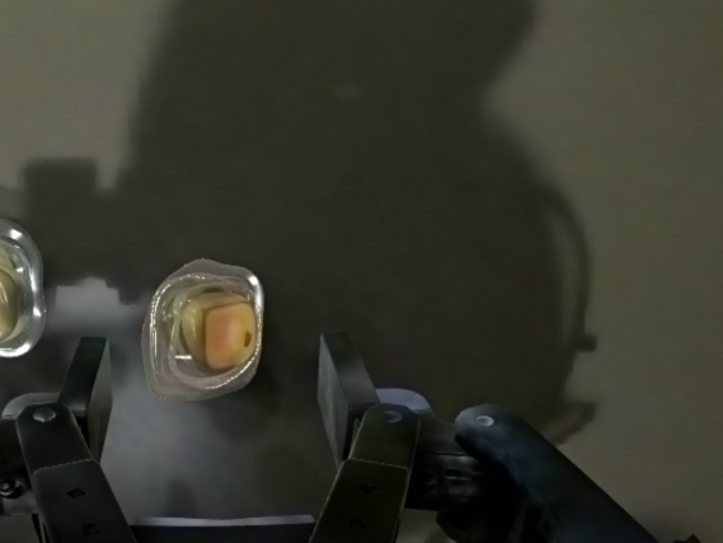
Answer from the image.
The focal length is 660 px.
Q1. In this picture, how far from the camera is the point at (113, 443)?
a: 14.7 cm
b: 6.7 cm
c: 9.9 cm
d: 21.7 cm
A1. d: 21.7 cm

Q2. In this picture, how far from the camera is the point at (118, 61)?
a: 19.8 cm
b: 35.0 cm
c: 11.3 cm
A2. a: 19.8 cm

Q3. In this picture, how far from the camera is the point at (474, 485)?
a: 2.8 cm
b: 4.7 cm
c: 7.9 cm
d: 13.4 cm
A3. d: 13.4 cm

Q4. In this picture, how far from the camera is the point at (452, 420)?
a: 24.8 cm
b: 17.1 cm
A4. a: 24.8 cm

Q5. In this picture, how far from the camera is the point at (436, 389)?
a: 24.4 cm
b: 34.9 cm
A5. a: 24.4 cm

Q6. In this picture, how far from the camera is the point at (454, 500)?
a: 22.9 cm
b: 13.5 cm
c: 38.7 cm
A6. b: 13.5 cm

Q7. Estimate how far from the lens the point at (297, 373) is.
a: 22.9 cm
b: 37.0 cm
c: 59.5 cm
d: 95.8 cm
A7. a: 22.9 cm

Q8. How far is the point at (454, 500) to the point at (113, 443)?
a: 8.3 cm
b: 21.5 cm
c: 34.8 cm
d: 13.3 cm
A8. d: 13.3 cm

